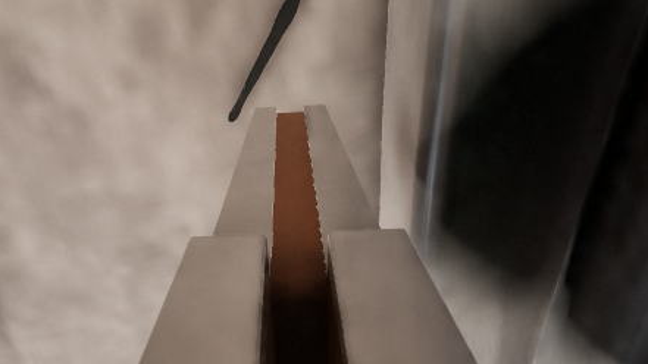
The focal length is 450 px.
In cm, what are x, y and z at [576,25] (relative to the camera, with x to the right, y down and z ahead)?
(10.0, -6.3, 19.1)

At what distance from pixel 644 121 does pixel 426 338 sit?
0.628 ft

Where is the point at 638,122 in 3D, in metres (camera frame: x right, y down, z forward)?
(0.116, -0.022, 0.181)

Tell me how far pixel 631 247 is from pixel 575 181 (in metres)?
0.047

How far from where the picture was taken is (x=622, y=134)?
7.49 inches

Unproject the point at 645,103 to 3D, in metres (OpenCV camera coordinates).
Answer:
(0.116, -0.029, 0.177)

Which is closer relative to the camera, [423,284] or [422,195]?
[423,284]

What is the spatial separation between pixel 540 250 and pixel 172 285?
256 millimetres

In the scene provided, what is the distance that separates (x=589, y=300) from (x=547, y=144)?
72mm

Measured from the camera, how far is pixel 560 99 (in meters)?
0.207

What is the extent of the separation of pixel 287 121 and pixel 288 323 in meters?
0.041

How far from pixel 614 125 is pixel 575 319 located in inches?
3.69

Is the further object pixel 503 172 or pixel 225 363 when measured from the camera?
pixel 503 172

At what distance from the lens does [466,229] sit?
240mm

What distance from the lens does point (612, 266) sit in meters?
0.203

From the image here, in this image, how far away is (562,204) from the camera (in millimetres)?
238

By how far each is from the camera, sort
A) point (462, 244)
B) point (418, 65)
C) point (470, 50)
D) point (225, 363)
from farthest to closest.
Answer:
point (462, 244)
point (418, 65)
point (470, 50)
point (225, 363)

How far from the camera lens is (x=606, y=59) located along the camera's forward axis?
200mm

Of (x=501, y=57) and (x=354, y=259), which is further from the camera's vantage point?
(x=501, y=57)

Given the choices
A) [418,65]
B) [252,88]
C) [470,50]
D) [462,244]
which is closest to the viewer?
[470,50]

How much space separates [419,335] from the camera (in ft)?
0.087

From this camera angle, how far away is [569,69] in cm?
20.0

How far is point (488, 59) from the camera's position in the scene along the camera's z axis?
194mm
